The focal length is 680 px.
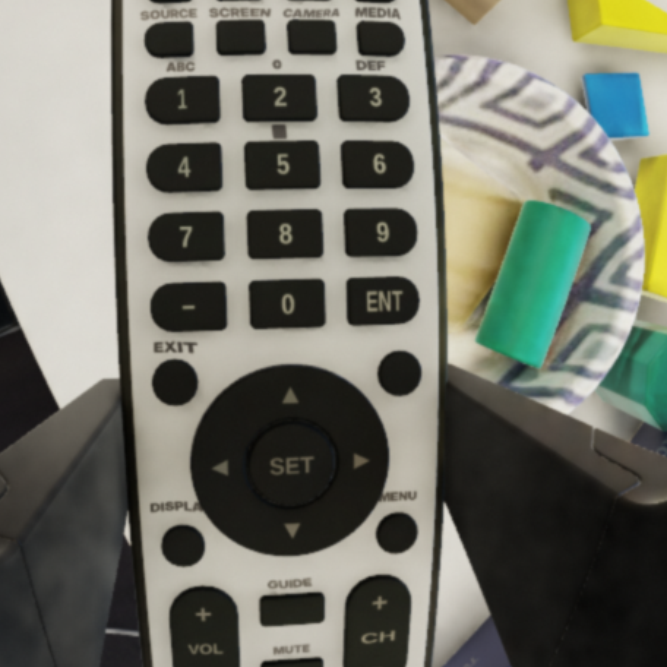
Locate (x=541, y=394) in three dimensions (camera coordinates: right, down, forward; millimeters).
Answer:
(84, 24, 263)

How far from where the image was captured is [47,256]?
0.869ft

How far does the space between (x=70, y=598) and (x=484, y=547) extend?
2.21 inches

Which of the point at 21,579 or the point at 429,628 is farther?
the point at 429,628

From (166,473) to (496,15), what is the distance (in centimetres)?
25.9

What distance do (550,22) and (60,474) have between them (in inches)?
11.44

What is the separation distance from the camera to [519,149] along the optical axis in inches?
10.71

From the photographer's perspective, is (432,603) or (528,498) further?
(432,603)

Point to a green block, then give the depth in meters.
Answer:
(540, 280), 0.251 meters

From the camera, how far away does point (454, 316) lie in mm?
274

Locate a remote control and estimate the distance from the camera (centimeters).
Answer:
(340,552), 10.2 centimeters

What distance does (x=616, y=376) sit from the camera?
26.9 centimetres

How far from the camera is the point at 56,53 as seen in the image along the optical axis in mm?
254

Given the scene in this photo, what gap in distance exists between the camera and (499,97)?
0.25 meters

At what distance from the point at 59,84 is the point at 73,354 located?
117 millimetres

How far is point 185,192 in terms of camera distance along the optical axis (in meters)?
0.09

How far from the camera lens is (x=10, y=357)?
99.1cm

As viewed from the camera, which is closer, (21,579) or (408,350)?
(21,579)

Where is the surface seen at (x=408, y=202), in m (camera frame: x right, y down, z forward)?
(0.011, -0.019, 0.098)
